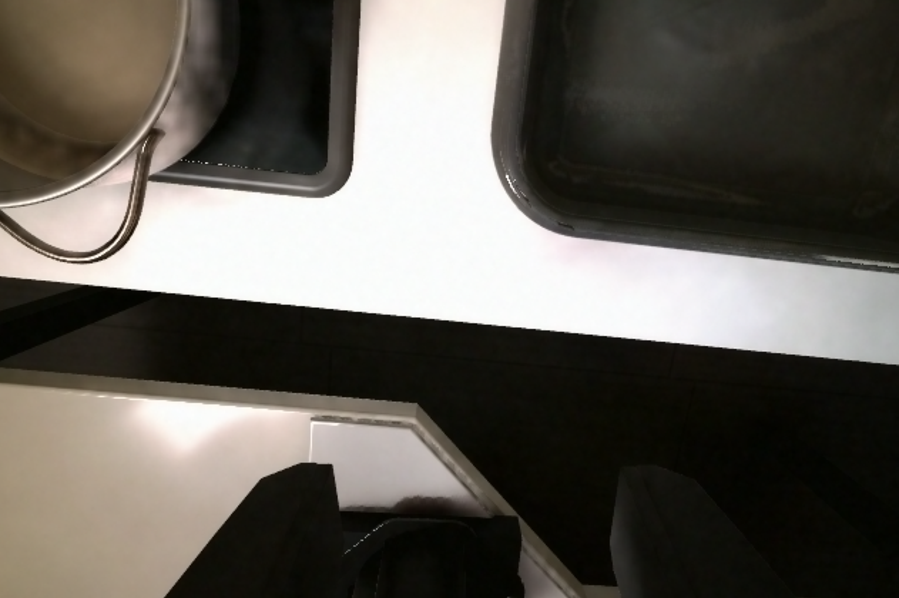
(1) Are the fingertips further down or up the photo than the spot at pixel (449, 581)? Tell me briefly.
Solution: In the photo, the fingertips appear further up.
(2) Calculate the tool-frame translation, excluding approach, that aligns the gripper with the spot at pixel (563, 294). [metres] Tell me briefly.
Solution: Go 0.035 metres right and 0.010 metres down.
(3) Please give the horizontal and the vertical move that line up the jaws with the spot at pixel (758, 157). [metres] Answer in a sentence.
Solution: Centering the claw on the spot at pixel (758, 157) means moving it 0.144 metres right and 0.032 metres up.
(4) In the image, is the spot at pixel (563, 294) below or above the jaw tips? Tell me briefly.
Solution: The spot at pixel (563, 294) appears above the jaw tips in the image.
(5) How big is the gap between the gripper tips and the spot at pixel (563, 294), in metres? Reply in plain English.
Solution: Distance from the fingertips to the spot at pixel (563, 294): 0.122 metres.
